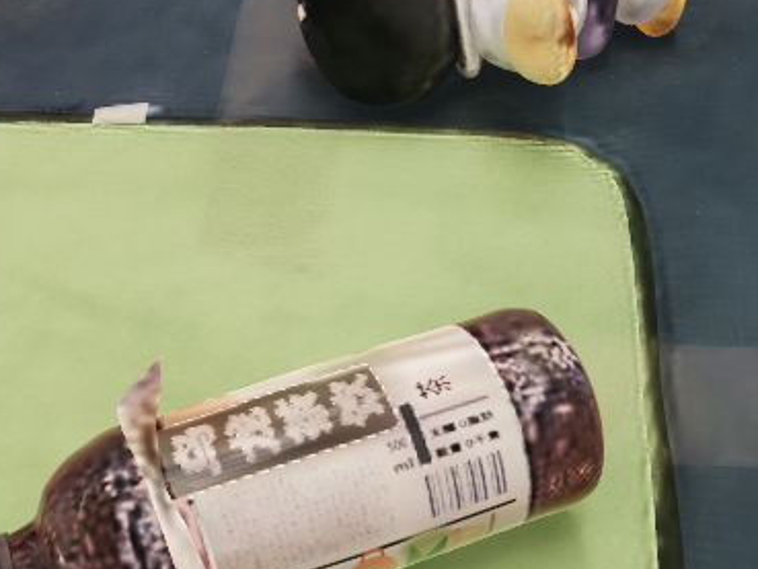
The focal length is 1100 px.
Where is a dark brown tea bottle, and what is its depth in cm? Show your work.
Pixel: (477, 454)
Edge pixels: (24, 524), (603, 444)
Apparent size = √((603 - 24)² + (524 - 444)²) = 585 px
Physical size ≈ 16.5 cm
Distance = focal length · physical size / apparent size = 1100 · 16.5 / 585 = 31.0 cm
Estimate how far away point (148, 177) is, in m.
0.454
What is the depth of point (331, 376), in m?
0.315
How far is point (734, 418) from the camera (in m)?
0.383
